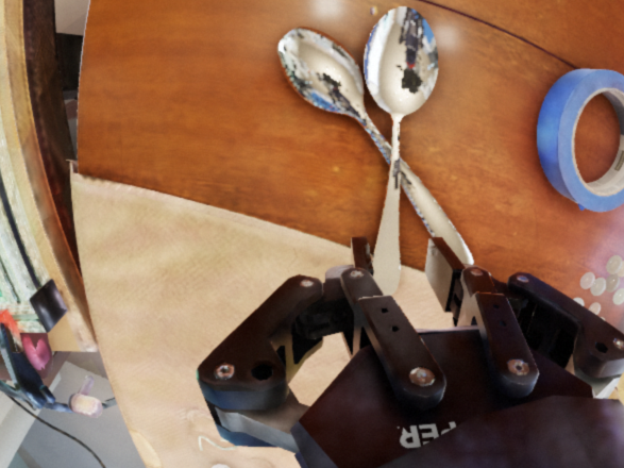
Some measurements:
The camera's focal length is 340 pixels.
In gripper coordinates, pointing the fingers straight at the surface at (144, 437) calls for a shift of 28 centimetres left and 29 centimetres down.
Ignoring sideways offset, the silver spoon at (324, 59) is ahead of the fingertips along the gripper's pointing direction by 5 centimetres.
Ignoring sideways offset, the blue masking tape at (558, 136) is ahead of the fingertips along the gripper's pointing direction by 4 centimetres.
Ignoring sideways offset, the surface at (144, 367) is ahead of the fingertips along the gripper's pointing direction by 6 centimetres.
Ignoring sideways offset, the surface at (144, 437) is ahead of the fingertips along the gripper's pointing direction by 6 centimetres.
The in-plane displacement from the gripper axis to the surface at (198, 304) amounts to 14 centimetres left and 8 centimetres down.
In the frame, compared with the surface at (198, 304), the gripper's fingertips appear higher.
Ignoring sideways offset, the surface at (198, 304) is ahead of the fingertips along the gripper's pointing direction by 6 centimetres.
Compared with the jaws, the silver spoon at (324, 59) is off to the left.
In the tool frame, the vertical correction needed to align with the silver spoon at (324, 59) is 10 centimetres up.
